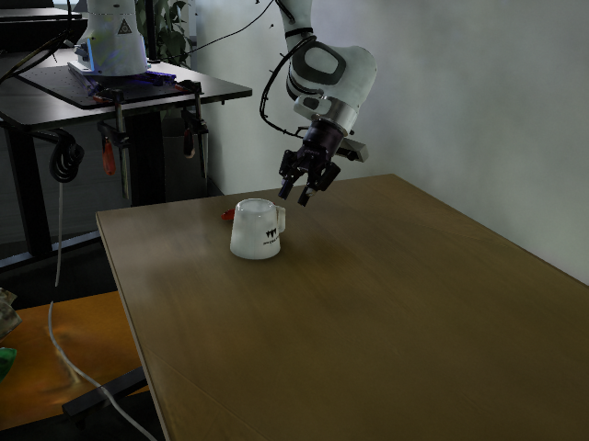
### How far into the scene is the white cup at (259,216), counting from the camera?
982 millimetres.

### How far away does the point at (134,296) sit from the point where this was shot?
882 millimetres.

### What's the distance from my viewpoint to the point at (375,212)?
1228 millimetres.

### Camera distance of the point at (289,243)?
1072 millimetres.

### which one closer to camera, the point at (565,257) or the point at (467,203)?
The point at (565,257).

